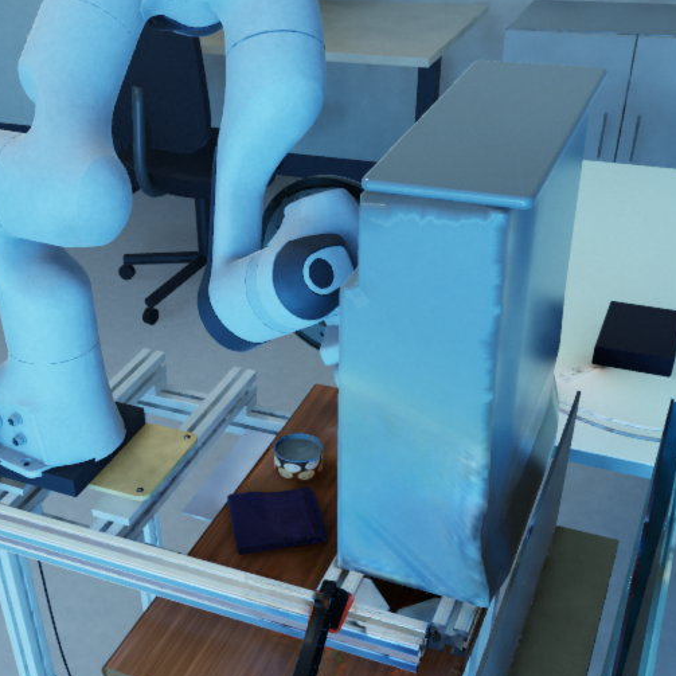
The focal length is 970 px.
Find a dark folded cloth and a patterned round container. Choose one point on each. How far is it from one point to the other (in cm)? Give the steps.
Dark folded cloth: pixel (285, 508), depth ≈ 120.9 cm
Patterned round container: pixel (294, 450), depth ≈ 128.0 cm
Gap in the image plane ≈ 7.4 cm
Depth gap = 128.0 − 120.9 = 7.1 cm
Total distance = √(gap in the image plane² + depth gap²) = √(7.4² + 7.1²) = 10.3 cm
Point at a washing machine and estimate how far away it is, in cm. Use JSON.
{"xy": [476, 270], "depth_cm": 79.6}
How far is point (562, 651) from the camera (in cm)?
106.0
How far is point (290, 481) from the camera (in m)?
1.27
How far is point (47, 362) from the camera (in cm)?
112.3
